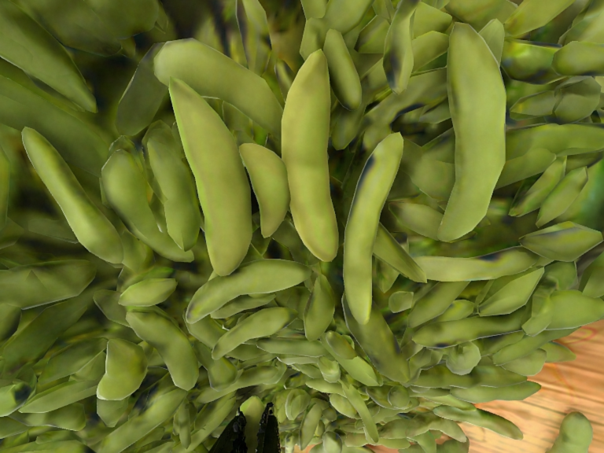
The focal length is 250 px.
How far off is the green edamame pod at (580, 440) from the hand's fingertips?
17.1cm.
